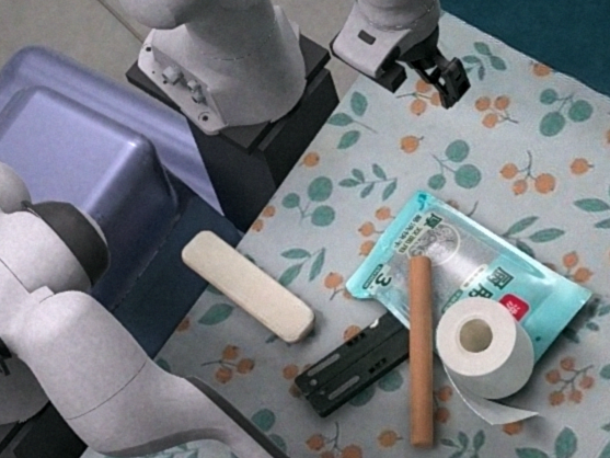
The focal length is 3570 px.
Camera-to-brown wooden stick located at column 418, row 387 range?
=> 4.28m
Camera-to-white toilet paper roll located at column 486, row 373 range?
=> 4.18m
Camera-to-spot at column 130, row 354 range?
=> 3.73m
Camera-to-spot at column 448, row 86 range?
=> 4.07m
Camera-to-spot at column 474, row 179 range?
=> 4.44m
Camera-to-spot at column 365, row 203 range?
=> 4.45m
